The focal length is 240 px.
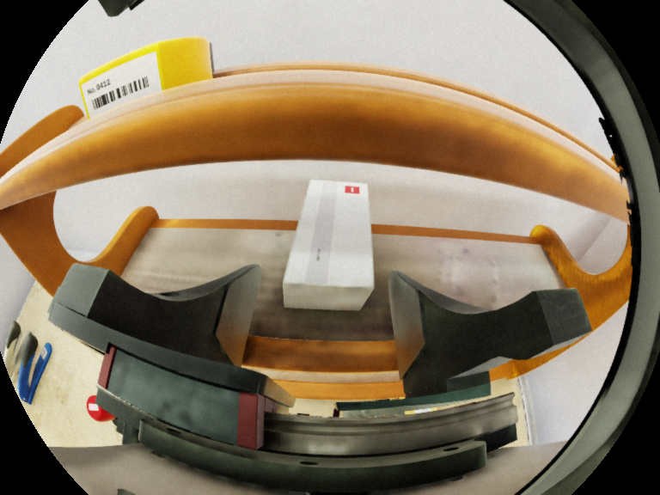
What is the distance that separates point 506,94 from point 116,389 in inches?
12.68

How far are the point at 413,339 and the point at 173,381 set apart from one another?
9.9cm

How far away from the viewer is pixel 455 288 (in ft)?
0.566

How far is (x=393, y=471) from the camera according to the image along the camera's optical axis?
0.019 metres

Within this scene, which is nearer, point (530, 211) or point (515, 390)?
point (515, 390)

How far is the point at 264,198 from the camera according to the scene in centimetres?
28.1

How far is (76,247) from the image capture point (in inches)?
13.95

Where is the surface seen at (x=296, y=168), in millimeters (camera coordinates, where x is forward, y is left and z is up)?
(251, 36, 88)

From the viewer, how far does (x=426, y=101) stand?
27mm

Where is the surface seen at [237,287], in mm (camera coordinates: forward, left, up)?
(111, 46, -20)

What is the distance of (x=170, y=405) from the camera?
0.077 ft

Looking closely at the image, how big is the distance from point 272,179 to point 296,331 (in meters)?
0.180

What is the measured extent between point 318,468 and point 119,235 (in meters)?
0.248

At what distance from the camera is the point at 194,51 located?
51mm

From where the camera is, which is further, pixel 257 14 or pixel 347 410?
pixel 257 14

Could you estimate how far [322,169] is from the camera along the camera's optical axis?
25.3 cm

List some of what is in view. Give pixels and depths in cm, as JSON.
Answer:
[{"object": "white cardboard box", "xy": [316, 269], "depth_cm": 13.8}]

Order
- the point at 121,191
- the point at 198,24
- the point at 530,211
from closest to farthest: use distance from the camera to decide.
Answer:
the point at 198,24 < the point at 121,191 < the point at 530,211
